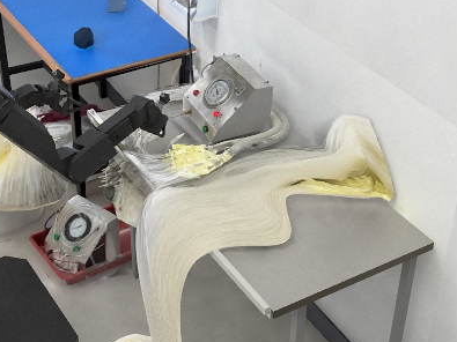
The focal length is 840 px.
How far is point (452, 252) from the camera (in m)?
2.46
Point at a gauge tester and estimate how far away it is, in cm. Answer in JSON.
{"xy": [76, 221], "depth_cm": 354.9}
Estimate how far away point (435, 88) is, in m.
2.34
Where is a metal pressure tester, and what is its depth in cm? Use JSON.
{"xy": [245, 102], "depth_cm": 288.5}
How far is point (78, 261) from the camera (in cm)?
347.1
